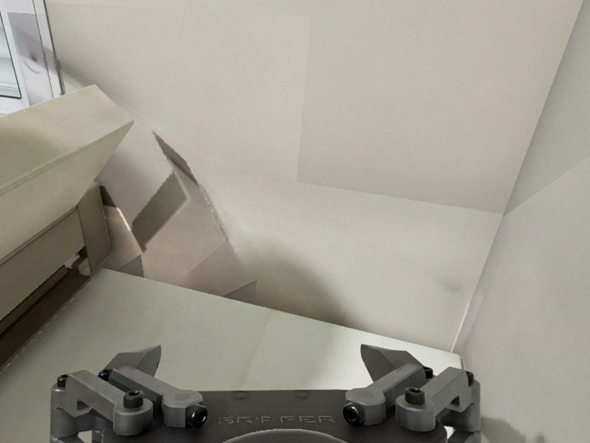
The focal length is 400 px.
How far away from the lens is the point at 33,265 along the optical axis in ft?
1.470

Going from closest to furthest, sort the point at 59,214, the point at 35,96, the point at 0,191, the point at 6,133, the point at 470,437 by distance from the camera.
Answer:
the point at 470,437
the point at 0,191
the point at 6,133
the point at 59,214
the point at 35,96

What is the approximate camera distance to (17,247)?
0.420 metres

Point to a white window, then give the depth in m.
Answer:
(45, 83), 0.489 m

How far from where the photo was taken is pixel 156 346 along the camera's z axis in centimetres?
19.8

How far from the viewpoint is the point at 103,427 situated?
0.452ft

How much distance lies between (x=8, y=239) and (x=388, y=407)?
39.4cm

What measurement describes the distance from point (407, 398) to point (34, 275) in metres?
0.477

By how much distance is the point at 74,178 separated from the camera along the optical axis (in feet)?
1.316

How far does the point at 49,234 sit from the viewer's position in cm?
46.6

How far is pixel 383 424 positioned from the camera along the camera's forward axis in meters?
0.117

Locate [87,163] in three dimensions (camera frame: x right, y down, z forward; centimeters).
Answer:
(-21.6, -6.0, 39.8)

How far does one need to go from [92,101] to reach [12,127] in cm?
10.4

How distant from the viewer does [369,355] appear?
20.4 cm

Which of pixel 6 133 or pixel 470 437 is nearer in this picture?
pixel 470 437

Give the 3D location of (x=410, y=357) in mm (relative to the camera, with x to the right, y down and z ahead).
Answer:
(48, 57, 180)

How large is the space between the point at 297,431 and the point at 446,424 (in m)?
0.089

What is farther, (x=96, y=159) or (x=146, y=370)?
(x=96, y=159)
